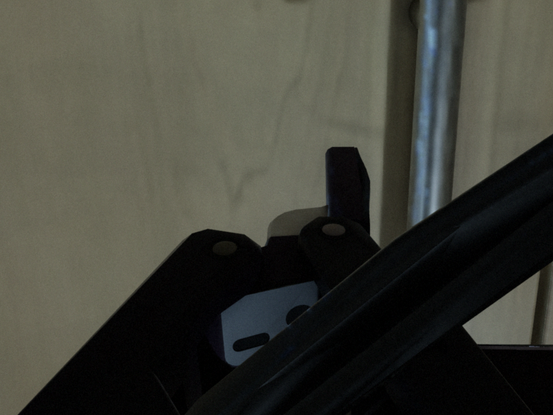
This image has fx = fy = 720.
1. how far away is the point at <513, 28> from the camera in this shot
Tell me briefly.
The depth is 20.9 centimeters.
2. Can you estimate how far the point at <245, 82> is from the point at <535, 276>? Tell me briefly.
Approximately 11.5 centimeters.
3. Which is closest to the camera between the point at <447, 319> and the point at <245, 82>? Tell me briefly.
The point at <447, 319> is closest.
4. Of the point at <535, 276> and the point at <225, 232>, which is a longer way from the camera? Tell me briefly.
Looks like the point at <535, 276>.
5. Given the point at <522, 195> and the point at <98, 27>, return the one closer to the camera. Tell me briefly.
The point at <522, 195> is in front.
